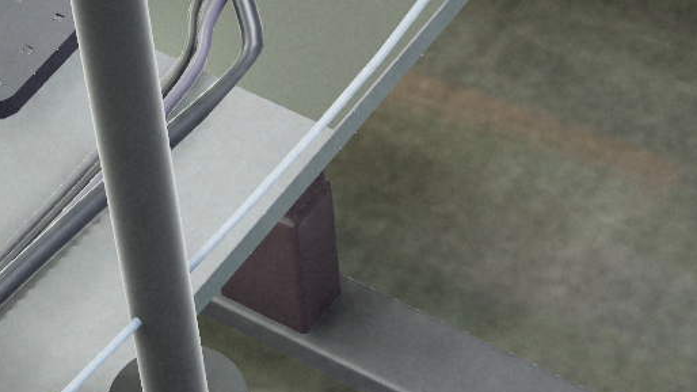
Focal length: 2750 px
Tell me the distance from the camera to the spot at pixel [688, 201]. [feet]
In camera coordinates, the spot at pixel [688, 201] has a depth of 7.4 feet.
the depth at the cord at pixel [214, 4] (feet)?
Measured from the camera, the cord at pixel [214, 4] is 4.5 feet away.
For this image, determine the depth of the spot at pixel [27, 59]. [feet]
Along the camera's viewing axis, the spot at pixel [27, 59] is 4.4 feet out.
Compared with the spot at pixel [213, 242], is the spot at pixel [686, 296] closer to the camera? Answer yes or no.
No.
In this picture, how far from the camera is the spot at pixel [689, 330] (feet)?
The scene depth at the spot at pixel [689, 330] is 7.1 feet.
